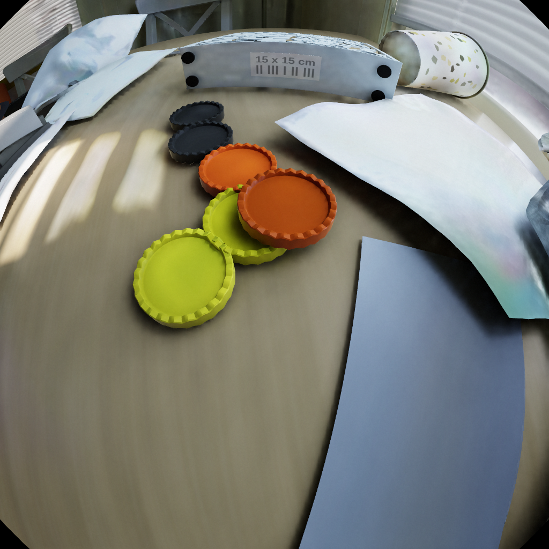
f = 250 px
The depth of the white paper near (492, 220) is 8.4cm.
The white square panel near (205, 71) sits 13.8cm from the camera.
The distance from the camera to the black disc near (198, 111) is 12.6cm.
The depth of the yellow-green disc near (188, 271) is 7.5cm.
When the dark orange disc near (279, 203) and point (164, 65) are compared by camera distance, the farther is point (164, 65).
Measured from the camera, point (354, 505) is 4.5cm away.
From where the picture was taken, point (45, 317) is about 7.0cm away.
